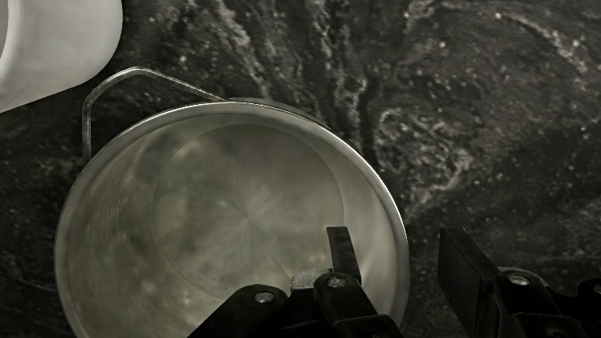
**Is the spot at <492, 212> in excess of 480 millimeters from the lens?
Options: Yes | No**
No

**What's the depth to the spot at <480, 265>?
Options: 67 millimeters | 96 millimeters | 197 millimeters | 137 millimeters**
137 millimeters

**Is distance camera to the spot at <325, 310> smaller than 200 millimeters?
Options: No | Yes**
Yes

